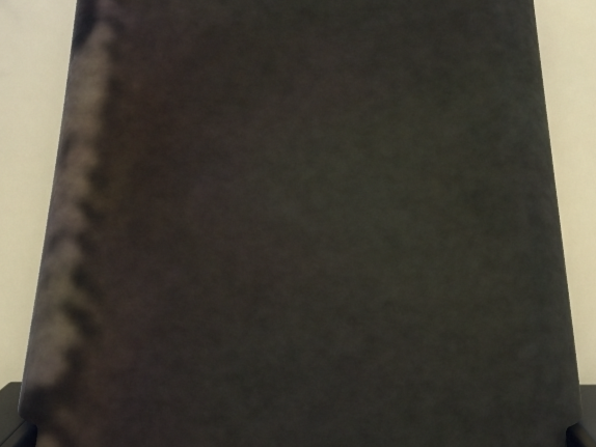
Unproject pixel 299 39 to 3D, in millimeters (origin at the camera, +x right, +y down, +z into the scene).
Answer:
(0, -18, 75)

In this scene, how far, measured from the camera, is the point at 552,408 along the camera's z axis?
0.061 meters

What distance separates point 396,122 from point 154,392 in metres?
0.033

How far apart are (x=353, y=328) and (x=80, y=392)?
0.023 metres

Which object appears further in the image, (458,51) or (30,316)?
(30,316)

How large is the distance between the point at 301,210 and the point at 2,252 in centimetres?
5.8

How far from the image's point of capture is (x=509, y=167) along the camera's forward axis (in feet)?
0.227

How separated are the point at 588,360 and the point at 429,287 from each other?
4.5cm

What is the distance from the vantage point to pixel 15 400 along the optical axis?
6.8 cm

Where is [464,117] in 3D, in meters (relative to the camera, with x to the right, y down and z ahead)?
(0.016, -0.010, 0.071)

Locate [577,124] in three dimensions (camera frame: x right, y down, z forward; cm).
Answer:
(4.2, -1.5, 11.1)

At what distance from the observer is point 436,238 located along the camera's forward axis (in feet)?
0.220

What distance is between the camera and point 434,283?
66mm

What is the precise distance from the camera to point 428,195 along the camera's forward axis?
6.9 centimetres

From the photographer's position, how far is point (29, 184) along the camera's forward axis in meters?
0.112

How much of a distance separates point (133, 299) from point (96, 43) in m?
0.027

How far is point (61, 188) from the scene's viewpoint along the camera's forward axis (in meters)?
0.071

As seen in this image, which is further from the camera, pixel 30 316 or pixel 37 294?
pixel 30 316

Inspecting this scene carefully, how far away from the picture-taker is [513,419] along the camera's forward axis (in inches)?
2.41
